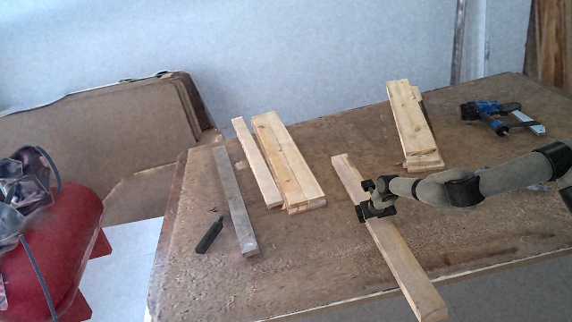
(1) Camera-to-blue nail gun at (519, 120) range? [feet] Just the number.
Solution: 6.3
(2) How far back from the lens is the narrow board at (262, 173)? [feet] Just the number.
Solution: 6.3
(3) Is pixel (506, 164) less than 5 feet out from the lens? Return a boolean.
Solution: True
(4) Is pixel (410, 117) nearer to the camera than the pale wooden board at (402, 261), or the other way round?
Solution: pale wooden board at (402, 261)
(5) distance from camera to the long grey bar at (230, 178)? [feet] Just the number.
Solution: 6.4
